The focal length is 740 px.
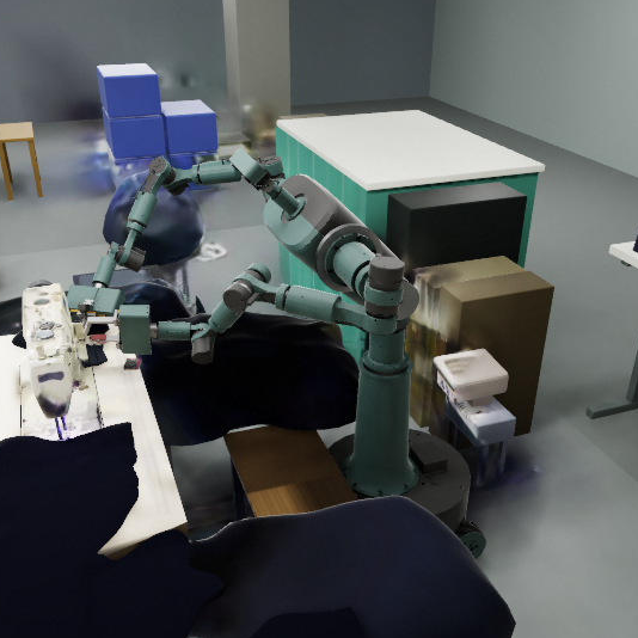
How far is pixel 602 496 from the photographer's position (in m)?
2.665

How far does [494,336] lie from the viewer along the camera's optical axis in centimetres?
272.2

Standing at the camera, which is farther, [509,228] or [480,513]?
[509,228]

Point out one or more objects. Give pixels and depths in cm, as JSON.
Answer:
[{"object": "white sewing machine", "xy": [74, 408], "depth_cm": 182.2}, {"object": "large black fabric", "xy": [31, 484], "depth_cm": 155.3}]

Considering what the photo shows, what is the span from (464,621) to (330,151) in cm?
246.1

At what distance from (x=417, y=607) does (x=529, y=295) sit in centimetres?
163.8

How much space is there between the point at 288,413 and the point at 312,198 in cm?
70.1

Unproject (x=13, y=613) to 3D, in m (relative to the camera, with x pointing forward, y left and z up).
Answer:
(1.248, 0.523, -0.504)

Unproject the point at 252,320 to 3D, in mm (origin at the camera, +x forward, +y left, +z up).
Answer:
(2347, 210, -6)

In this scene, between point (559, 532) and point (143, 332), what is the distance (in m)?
1.569

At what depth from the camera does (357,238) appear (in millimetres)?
1712

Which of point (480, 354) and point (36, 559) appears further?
point (480, 354)

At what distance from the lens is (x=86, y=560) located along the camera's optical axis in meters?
1.357

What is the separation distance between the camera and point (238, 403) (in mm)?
2212

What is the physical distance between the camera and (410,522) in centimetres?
147.8

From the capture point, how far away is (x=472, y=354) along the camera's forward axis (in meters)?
2.693

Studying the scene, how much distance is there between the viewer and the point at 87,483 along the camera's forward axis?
61.27 inches

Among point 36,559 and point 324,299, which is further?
point 324,299
